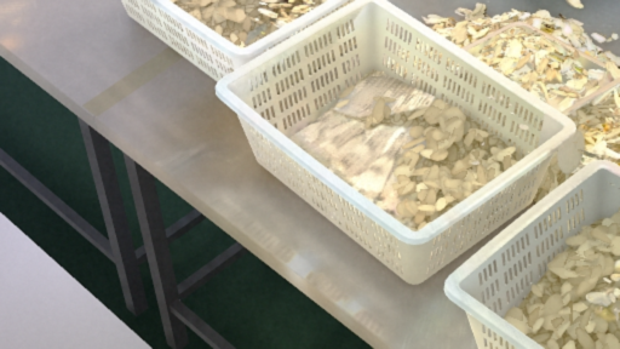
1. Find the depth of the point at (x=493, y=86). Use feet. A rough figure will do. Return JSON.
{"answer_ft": 8}
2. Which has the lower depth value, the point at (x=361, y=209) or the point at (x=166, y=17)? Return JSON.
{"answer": "point at (x=361, y=209)"}
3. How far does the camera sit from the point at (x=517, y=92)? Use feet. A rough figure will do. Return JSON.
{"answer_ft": 8}
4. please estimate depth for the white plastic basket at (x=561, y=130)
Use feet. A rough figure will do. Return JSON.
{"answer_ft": 8}
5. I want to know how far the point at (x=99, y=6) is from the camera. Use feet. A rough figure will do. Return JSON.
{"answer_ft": 10}
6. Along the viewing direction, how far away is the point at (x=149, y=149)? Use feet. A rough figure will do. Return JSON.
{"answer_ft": 9}
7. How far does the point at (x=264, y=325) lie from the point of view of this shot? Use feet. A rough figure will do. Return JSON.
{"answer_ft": 11}
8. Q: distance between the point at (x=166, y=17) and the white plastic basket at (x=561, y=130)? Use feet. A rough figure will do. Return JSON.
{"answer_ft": 3}
